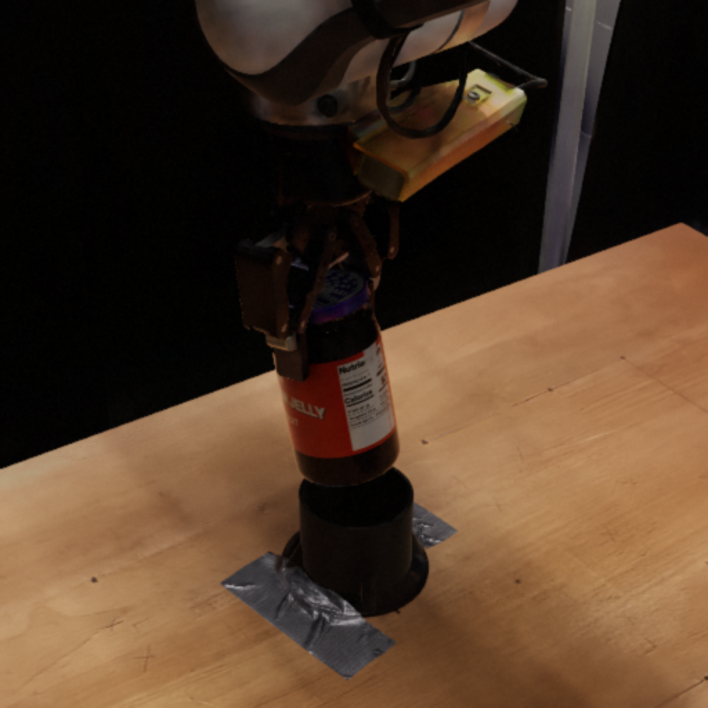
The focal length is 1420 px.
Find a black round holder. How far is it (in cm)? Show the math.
Location: (354, 560)
Edge pixels: (289, 636), (411, 484)
Size in the image = sqrt((411 - 289)^2 + (636 - 484)^2) = 195 px
Real size ≈ 13.4 cm
Depth = focal length * real size / size in the image = 1420 * 13.4 / 195 = 97.6 cm
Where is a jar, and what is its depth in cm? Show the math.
Location: (345, 403)
Edge pixels: (283, 408), (391, 387)
Size in the image = sqrt((391 - 283)^2 + (408 - 387)^2) = 110 px
Real size ≈ 7.2 cm
Depth = focal length * real size / size in the image = 1420 * 7.2 / 110 = 92.9 cm
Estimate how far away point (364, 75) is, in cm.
69.4
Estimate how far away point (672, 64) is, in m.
1.483
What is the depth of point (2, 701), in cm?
89.4
